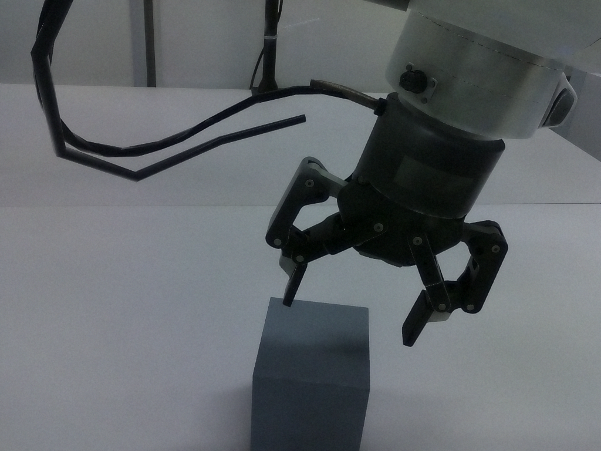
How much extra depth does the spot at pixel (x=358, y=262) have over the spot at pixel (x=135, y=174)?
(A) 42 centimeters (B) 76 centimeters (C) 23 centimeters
(A) 42 centimeters
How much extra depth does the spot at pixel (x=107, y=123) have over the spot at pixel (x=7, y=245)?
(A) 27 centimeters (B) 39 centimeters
(B) 39 centimeters
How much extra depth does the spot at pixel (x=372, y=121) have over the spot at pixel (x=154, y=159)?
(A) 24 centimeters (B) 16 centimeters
(A) 24 centimeters
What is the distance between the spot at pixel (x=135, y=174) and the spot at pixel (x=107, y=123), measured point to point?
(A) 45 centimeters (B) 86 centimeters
(B) 86 centimeters
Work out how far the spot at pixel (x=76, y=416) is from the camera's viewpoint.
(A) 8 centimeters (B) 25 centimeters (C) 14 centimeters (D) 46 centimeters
(D) 46 centimeters
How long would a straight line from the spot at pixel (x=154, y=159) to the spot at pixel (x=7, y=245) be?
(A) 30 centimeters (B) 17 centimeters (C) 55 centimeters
(A) 30 centimeters
